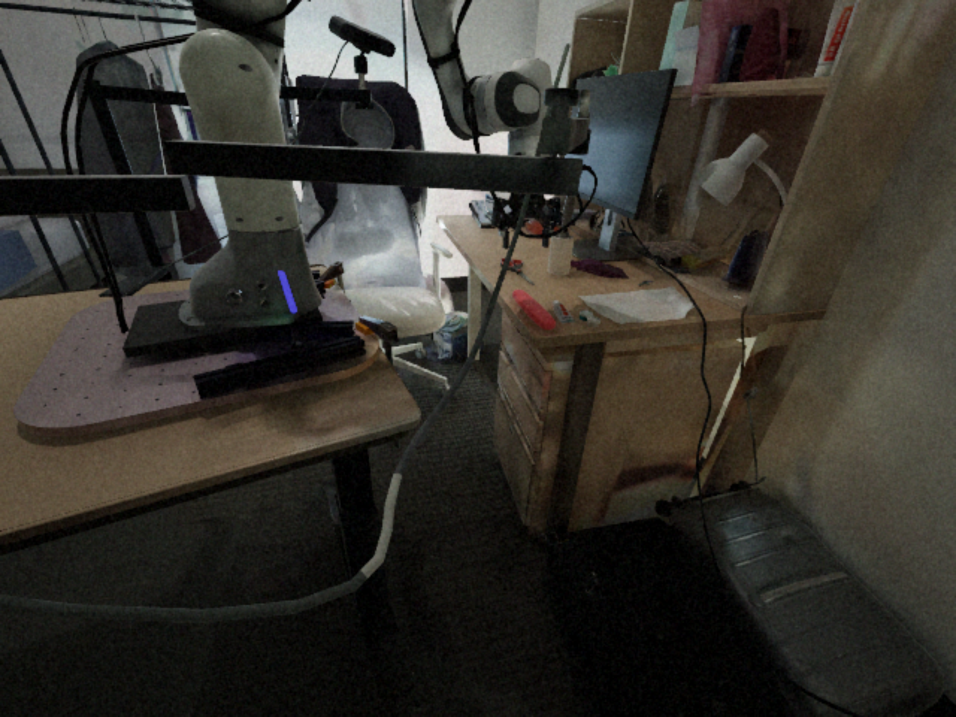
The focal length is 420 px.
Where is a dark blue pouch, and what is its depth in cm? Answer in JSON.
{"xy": [747, 248], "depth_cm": 107.8}
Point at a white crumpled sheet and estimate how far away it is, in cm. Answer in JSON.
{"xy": [620, 309], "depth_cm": 102.6}
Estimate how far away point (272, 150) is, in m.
0.352
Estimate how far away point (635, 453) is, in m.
1.244
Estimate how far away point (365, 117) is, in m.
1.677
